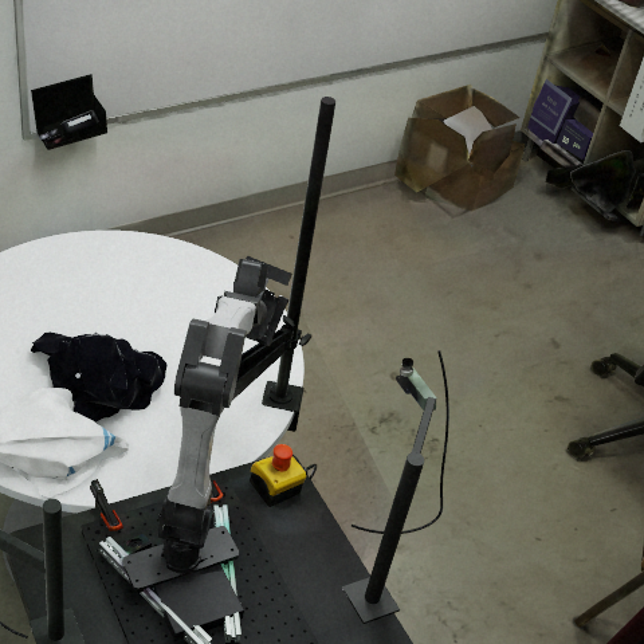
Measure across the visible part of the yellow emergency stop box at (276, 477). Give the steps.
Real span ≈ 10.4 cm
Edges: (254, 488), (303, 466)
Apparent span = √((303 - 254)² + (488 - 466)²) = 54 px
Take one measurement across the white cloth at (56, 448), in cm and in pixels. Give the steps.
Real span ≈ 23.1 cm
Edges: (7, 405), (88, 476)
Apparent span = √((88 - 7)² + (476 - 405)²) = 108 px
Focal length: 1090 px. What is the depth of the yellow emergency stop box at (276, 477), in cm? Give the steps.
Distance from the camera = focal length · real span / apparent span = 1090 · 10.4 / 54 = 209.9 cm
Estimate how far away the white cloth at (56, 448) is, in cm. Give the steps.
Distance from the camera = focal length · real span / apparent span = 1090 · 23.1 / 108 = 233.1 cm
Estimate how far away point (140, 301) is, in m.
2.663
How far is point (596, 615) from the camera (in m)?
2.821
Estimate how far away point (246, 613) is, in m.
1.899
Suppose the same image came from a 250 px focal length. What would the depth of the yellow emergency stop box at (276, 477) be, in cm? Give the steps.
Distance from the camera = focal length · real span / apparent span = 250 · 10.4 / 54 = 48.1 cm
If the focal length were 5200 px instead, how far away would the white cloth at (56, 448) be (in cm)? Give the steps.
Distance from the camera = focal length · real span / apparent span = 5200 · 23.1 / 108 = 1112.2 cm
